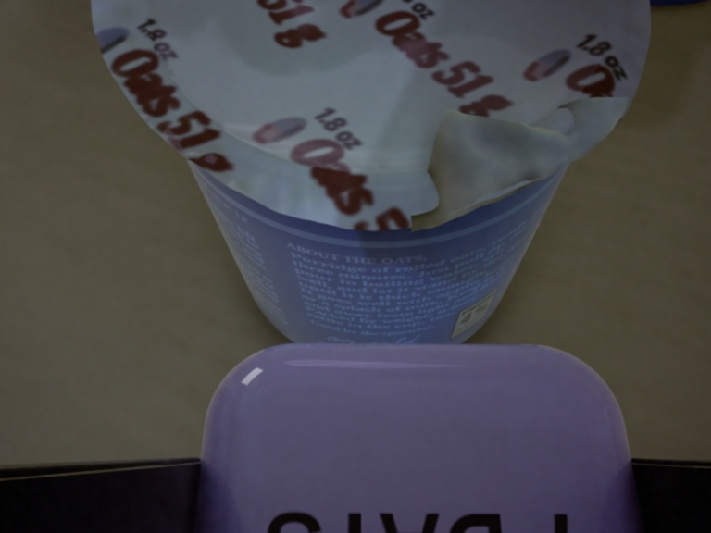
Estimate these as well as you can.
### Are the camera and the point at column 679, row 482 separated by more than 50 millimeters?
yes

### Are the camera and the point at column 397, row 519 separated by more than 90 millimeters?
no

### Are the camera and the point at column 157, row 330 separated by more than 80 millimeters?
yes

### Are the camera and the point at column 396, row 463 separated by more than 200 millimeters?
no

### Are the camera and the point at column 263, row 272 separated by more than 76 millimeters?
yes

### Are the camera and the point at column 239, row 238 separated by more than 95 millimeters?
yes

